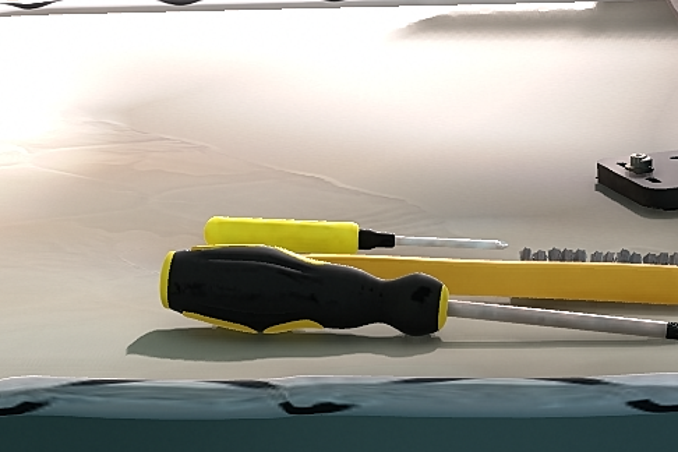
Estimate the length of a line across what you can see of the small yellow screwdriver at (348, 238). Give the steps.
Real span ≈ 13.6 cm
Edge pixels: (203, 232), (509, 245)
Span in the image = sqrt((509 - 203)^2 + (245 - 232)^2) = 306 px
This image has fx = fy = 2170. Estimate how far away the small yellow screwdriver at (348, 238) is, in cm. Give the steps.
Distance = focal length * real span / span in the image = 2170 * 13.6 / 306 = 96.4 cm
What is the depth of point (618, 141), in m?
1.199
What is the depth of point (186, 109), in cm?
124.8
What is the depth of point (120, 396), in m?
0.755
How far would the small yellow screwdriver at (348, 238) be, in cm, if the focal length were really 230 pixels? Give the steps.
Distance = focal length * real span / span in the image = 230 * 13.6 / 306 = 10.2 cm
